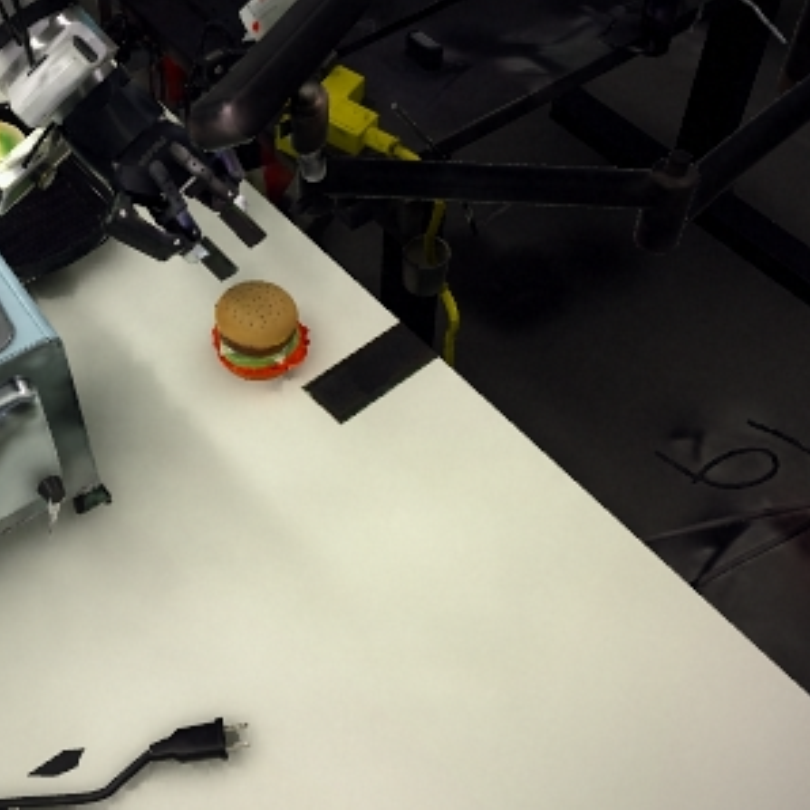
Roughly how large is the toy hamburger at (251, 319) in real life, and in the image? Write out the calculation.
Real size ~ 8.3 cm
Edge pixels: (234, 285), (279, 375)
Size in the image = sqrt((279 - 234)**2 + (375 - 285)**2) = 101 px
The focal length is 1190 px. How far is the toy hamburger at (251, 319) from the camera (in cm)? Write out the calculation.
Distance = focal length * real size / size in the image = 1190 * 8.3 / 101 = 97.8 cm
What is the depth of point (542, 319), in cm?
202.6
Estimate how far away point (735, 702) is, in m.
0.796
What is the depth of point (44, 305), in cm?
106.9
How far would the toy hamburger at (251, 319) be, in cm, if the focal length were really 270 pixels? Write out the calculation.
Distance = focal length * real size / size in the image = 270 * 8.3 / 101 = 22.2 cm
